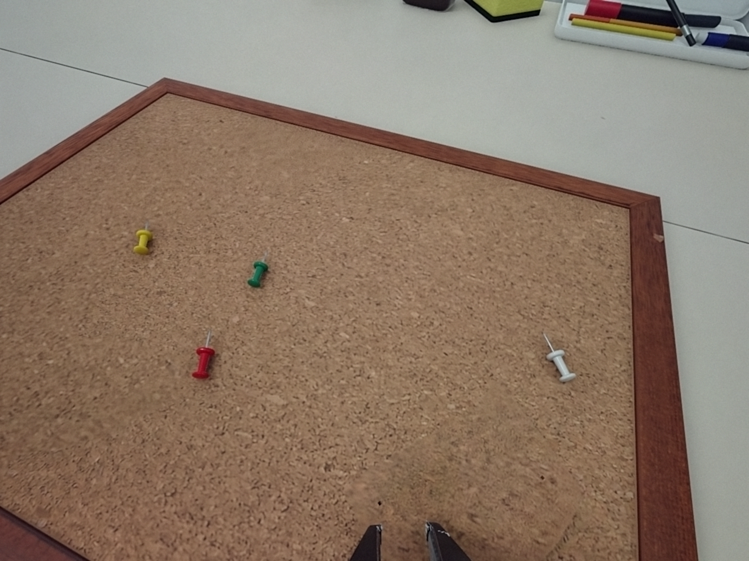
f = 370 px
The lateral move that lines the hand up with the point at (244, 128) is 4.2 inches left.
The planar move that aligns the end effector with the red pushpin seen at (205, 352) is 3.3 inches left and 1.1 inches up.
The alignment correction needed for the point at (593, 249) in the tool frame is 4.7 inches right and 2.5 inches up.
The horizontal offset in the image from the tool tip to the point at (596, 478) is 3.0 inches right.
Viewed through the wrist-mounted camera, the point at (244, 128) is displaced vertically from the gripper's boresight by 5.5 inches up.
